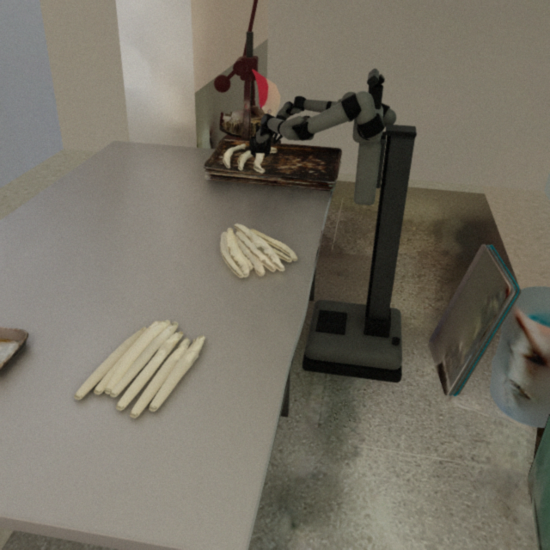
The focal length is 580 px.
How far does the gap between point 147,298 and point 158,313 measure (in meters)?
0.099

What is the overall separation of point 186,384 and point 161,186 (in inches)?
57.15

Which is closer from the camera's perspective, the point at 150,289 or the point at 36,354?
the point at 36,354

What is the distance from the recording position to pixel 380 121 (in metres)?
2.287

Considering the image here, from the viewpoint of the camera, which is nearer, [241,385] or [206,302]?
[241,385]

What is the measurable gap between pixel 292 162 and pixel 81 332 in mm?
1604

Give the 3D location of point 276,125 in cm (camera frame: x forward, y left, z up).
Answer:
(250.5, -0.6, 65.0)

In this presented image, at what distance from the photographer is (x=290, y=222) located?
245.8 cm

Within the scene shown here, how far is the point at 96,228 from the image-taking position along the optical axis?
2357mm

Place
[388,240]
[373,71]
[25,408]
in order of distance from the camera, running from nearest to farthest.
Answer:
[25,408], [373,71], [388,240]

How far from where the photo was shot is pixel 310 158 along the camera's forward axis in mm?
3034

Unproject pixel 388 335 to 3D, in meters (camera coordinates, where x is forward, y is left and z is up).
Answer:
(2.885, -0.564, -0.302)

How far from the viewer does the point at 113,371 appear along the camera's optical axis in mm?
1547

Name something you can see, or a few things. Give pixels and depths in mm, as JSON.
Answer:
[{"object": "white dough rope", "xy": [265, 260], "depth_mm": 2087}, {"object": "thin rectangular panel", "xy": [452, 340], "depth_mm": 2965}]

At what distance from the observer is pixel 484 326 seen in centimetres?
268.4

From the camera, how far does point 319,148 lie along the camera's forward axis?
10.224ft

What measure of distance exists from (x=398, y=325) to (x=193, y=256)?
51.24 inches

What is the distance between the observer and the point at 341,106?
7.468 feet
